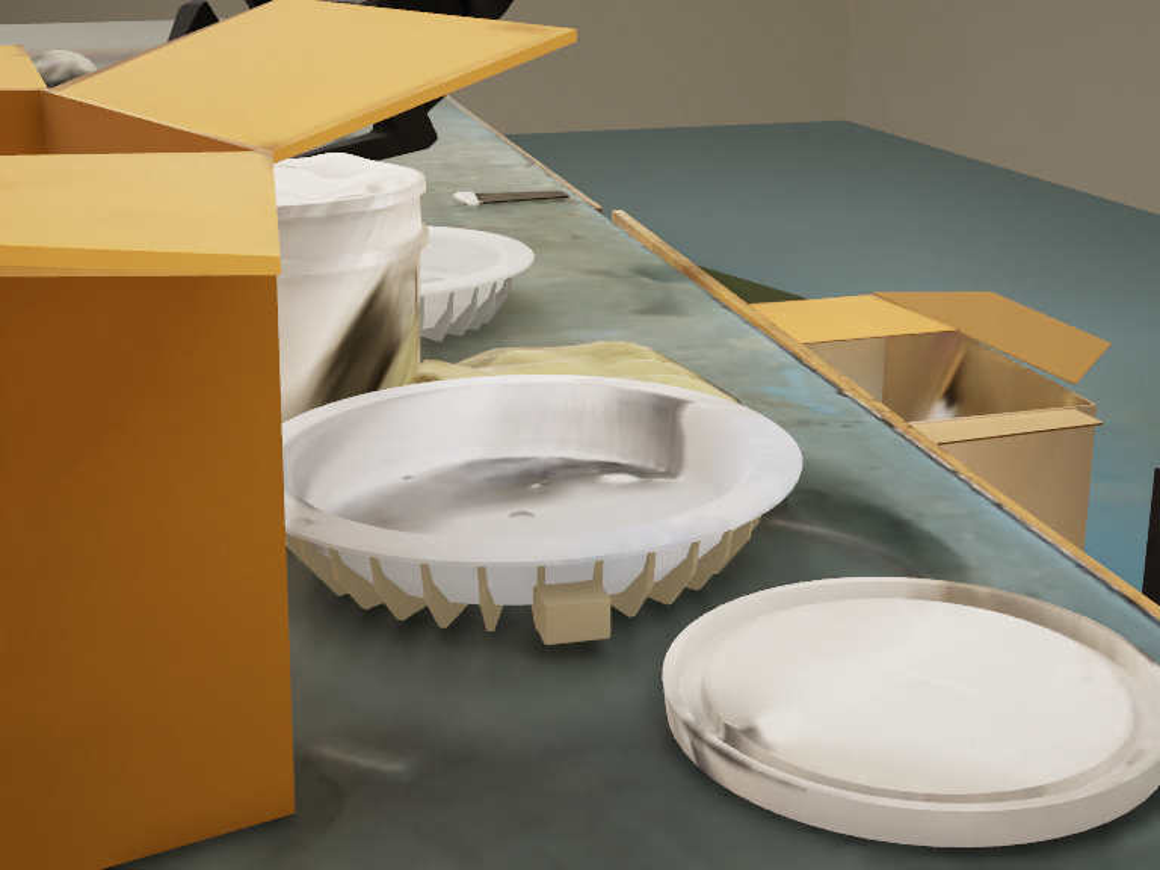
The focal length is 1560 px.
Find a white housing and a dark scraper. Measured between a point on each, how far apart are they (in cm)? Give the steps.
White housing: pixel (530, 529), depth: about 46.8 cm
Dark scraper: pixel (508, 197), depth: about 109.1 cm
Offset in the image plane: about 19.8 cm
Depth offset = 109.1 - 46.8 = 62.3 cm
Total distance = sqrt(offset in the image plane^2 + depth offset^2) = sqrt(19.8^2 + 62.3^2) = 65.4 cm
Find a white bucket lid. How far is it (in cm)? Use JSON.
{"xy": [887, 737], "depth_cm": 35.2}
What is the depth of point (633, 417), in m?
0.529
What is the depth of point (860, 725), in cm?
35.8
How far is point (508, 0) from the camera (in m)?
0.723
